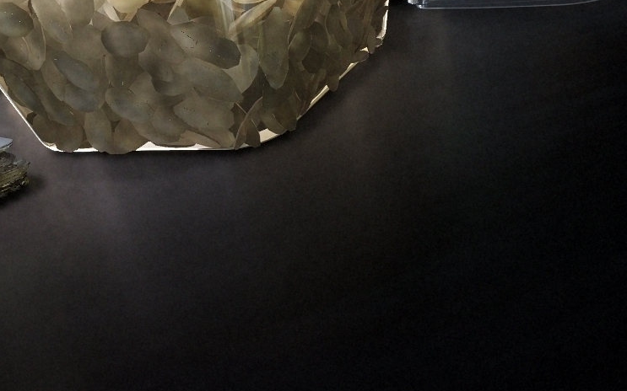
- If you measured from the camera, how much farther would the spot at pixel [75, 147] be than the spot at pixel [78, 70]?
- Around 2.2 cm deeper.
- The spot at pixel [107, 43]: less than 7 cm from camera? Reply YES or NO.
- NO.
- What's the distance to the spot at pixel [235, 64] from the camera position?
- 13.4 cm.
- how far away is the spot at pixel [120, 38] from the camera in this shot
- Its depth is about 13.6 cm.
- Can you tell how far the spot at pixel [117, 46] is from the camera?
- Approximately 13.8 cm.
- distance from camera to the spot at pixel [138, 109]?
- Depth: 15.1 cm.
